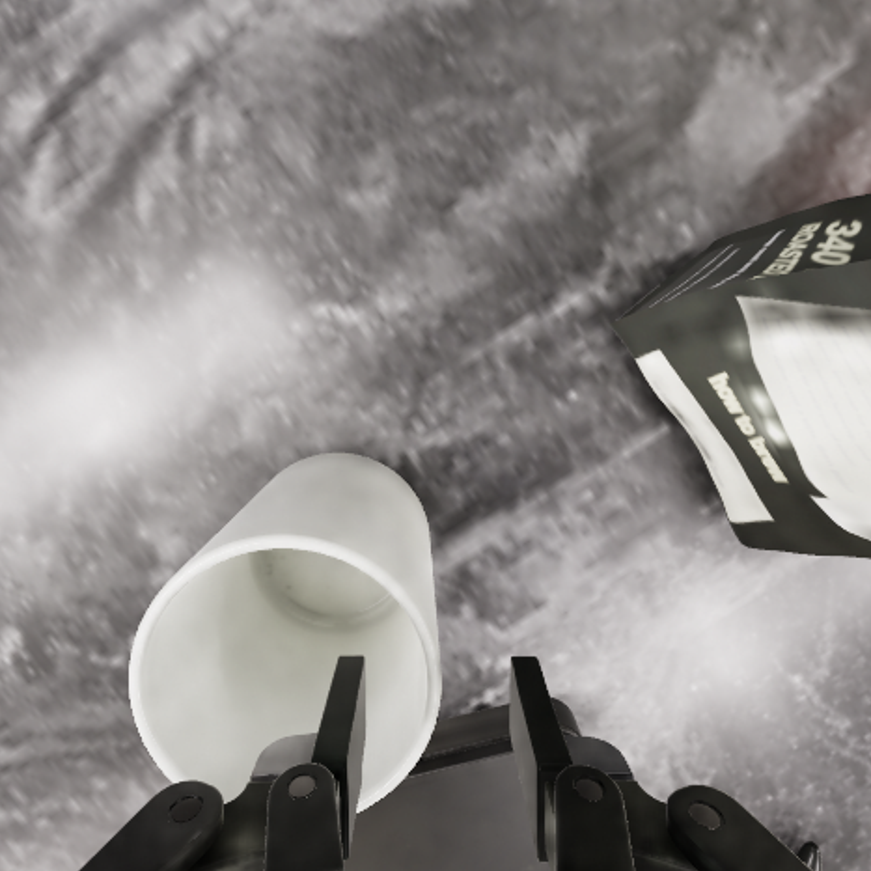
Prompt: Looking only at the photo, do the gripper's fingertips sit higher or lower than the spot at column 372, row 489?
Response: Lower.

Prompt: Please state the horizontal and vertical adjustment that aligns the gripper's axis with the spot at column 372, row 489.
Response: 2.2 centimeters to the left, then 4.2 centimeters up.

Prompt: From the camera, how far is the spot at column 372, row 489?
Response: ~18.7 centimeters.

